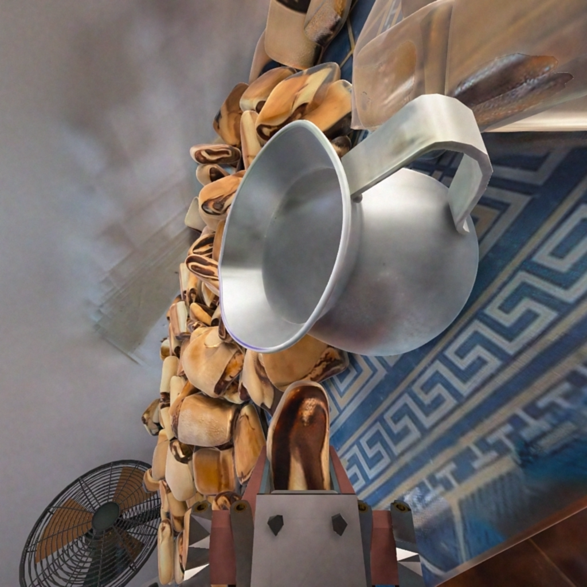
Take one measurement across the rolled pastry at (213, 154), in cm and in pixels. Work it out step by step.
Physical size: about 11.4 cm
Edges: (190, 154), (240, 154)
Size in pixels = 240 - 190 = 50 px
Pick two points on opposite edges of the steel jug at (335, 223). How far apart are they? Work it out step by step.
Physical size: about 19.5 cm
Edges: (225, 221), (474, 226)
Size in pixels = sqrt((474 - 225)^2 + (226 - 221)^2) = 249 px
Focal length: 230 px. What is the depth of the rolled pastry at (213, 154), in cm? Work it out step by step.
Distance from the camera = focal length * physical size / size in pixels = 230 * 11.4 / 50 = 52.4 cm
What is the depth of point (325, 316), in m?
0.153
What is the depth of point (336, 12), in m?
0.318
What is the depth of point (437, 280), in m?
0.147
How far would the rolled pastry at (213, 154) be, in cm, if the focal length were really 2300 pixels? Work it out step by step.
Distance from the camera = focal length * physical size / size in pixels = 2300 * 11.4 / 50 = 524.4 cm
